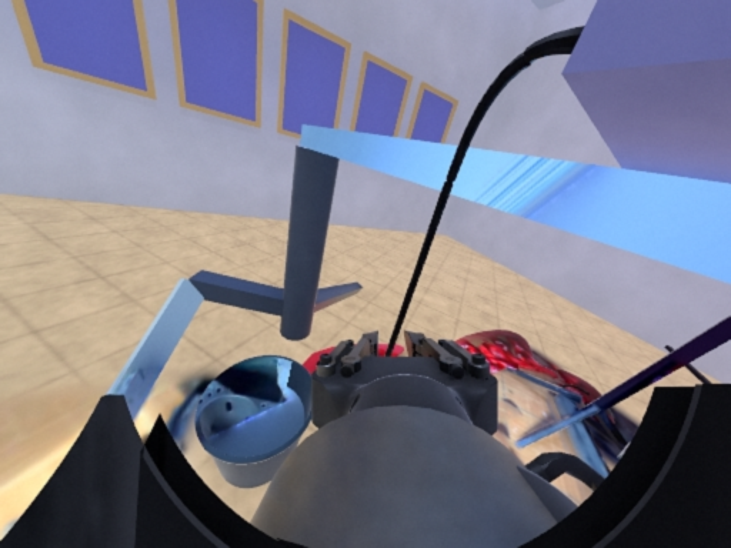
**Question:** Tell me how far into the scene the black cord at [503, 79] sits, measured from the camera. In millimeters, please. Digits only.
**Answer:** 103

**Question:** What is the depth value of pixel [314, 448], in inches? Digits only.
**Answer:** 1.6

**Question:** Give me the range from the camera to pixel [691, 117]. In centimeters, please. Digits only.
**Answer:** 6.1

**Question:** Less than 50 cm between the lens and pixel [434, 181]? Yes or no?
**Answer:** yes

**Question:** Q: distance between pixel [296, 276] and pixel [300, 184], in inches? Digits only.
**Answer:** 9.2

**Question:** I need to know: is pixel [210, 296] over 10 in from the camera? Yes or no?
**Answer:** yes

